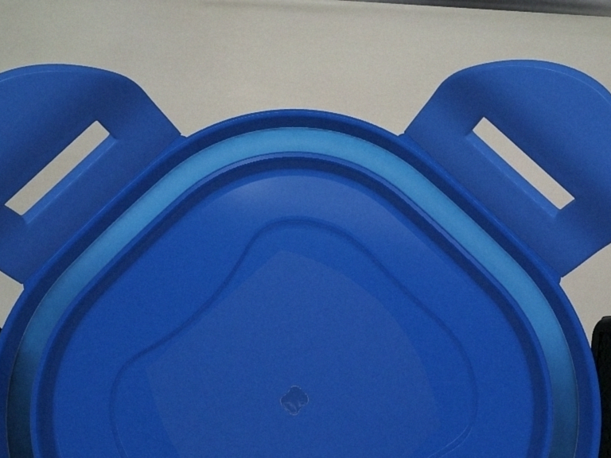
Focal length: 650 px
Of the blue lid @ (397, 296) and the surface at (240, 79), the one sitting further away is the surface at (240, 79).
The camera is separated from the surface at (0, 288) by 317 millimetres.
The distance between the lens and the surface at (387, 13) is 346 millimetres.
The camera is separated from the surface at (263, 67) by 347 millimetres.
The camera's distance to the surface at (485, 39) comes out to 324 millimetres.
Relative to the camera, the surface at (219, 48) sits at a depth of 360 millimetres.
